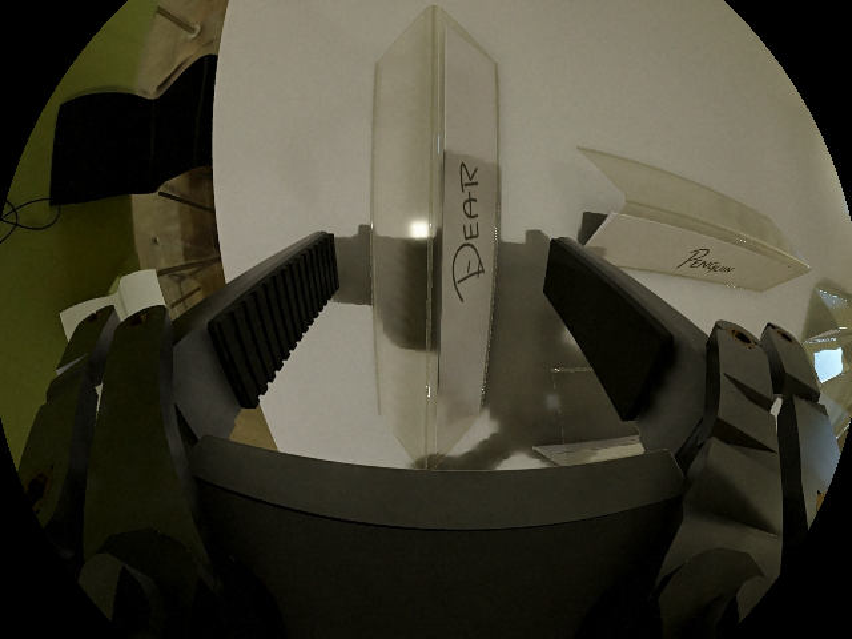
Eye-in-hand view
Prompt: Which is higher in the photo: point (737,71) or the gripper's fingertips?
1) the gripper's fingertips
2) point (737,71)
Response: 2

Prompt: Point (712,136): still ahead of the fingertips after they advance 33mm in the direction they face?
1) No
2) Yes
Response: 2

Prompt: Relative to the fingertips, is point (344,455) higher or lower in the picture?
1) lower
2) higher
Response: 1

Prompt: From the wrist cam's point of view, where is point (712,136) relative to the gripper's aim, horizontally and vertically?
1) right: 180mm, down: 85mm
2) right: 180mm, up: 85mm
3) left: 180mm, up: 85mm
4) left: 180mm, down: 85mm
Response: 2

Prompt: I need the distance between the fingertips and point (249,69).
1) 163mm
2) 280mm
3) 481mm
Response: 1

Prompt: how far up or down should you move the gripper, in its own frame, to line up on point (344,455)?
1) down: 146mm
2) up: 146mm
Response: 1

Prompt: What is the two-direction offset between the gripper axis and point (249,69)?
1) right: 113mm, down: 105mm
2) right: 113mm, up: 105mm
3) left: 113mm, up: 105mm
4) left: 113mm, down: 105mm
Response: 3

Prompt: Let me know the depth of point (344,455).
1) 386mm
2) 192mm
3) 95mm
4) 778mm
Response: 2

